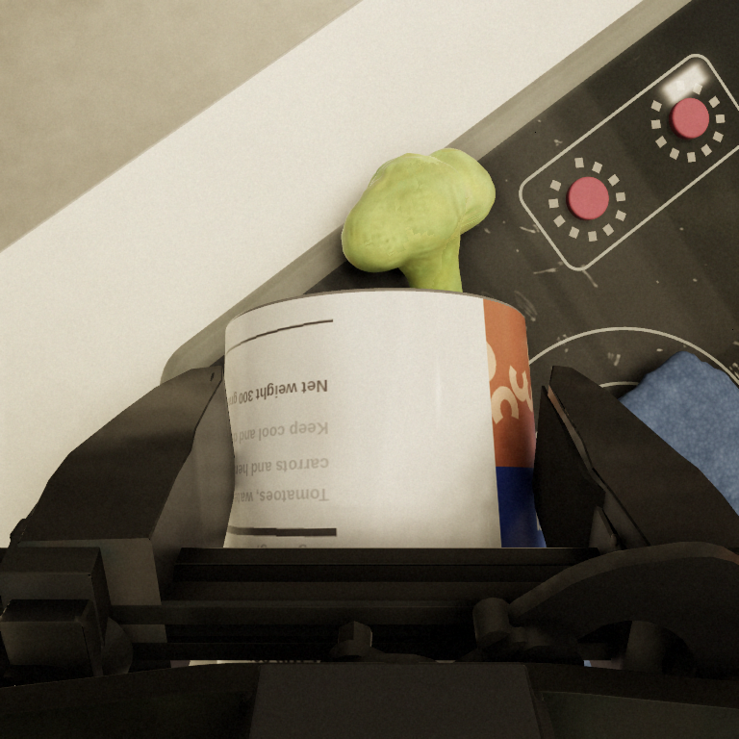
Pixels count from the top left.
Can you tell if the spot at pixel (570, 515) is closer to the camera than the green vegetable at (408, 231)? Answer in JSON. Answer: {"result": true}
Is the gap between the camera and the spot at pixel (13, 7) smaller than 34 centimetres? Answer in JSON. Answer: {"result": false}
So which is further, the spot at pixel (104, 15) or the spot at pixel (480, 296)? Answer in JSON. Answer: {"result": "spot at pixel (104, 15)"}
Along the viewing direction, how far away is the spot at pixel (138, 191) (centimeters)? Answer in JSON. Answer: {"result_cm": 18.0}
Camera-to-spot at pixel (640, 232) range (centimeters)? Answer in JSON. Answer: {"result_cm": 19.7}
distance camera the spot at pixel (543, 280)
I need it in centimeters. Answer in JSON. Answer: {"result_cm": 19.3}
